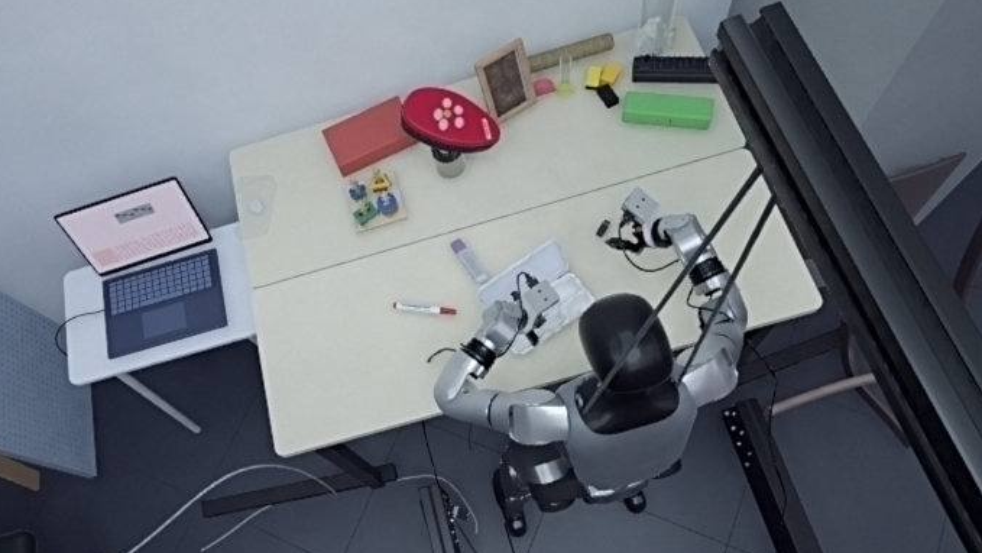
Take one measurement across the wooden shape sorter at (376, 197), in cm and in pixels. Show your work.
Real size ≈ 12.0 cm
Edges: (348, 206), (398, 191)
Apparent size = √((398 − 348)² + (206 − 191)²) = 52 px
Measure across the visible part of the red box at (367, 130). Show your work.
Real size ≈ 12.4 cm
Edges: (359, 113), (381, 160)
Apparent size = √((381 − 359)² + (160 − 113)²) = 52 px
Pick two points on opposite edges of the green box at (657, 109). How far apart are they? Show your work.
Real size ≈ 18.9 cm
Edges: (623, 106), (712, 114)
Apparent size = √((712 − 623)² + (114 − 106)²) = 89 px
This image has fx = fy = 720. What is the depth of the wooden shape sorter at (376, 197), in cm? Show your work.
Depth = focal length × real size ÷ apparent size = 720 × 12.0 ÷ 52 = 166.2 cm
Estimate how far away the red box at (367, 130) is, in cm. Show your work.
Depth = focal length × real size ÷ apparent size = 720 × 12.4 ÷ 52 = 171.7 cm
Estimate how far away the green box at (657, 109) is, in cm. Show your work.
Depth = focal length × real size ÷ apparent size = 720 × 18.9 ÷ 89 = 152.9 cm
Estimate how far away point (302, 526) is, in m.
2.211
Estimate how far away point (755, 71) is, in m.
0.437
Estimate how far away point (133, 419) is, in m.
2.417
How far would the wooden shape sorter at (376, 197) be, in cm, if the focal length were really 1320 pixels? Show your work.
Depth = focal length × real size ÷ apparent size = 1320 × 12.0 ÷ 52 = 304.6 cm
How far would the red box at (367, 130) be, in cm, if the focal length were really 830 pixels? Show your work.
Depth = focal length × real size ÷ apparent size = 830 × 12.4 ÷ 52 = 197.9 cm
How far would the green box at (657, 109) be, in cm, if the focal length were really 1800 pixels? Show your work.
Depth = focal length × real size ÷ apparent size = 1800 × 18.9 ÷ 89 = 382.2 cm
